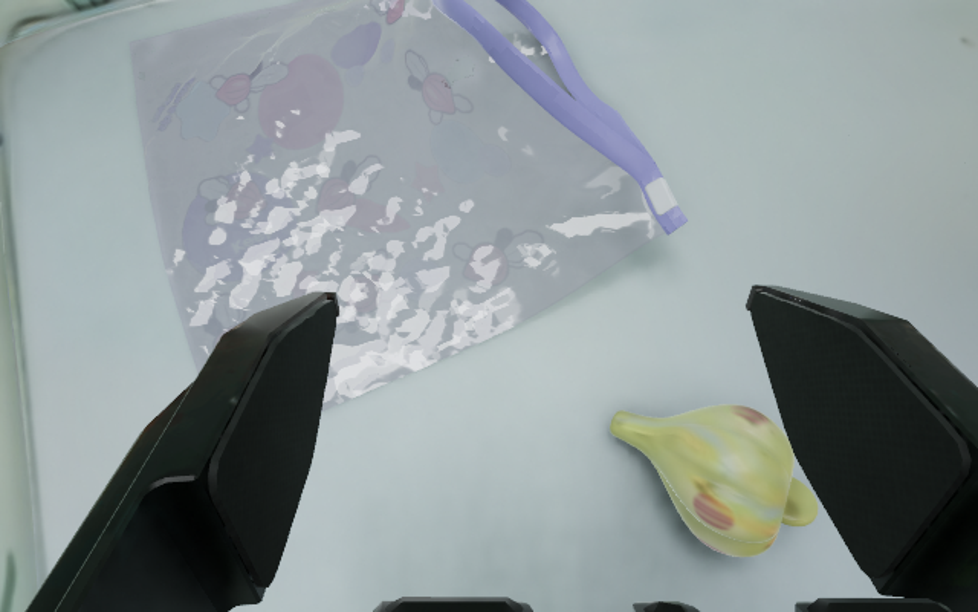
Before grasping the yellow garlic bulb, does the gripper need to go left? Nope.
How long is a straight line from the fingertips to pixel <737, 543>? Answer in a sentence. From the end effector fingertips to pixel <737, 543> it is 16.7 centimetres.
How far should you strafe to line up with pixel <624, 410>? Answer in a sentence. The left-right offset of pixel <624, 410> with respect to the end effector is 5.3 centimetres to the right.
In the direction the gripper is pointing, how far off is the yellow garlic bulb? Answer in a sentence. The remaining forward travel before the fingers are even with the yellow garlic bulb is 4.8 centimetres.
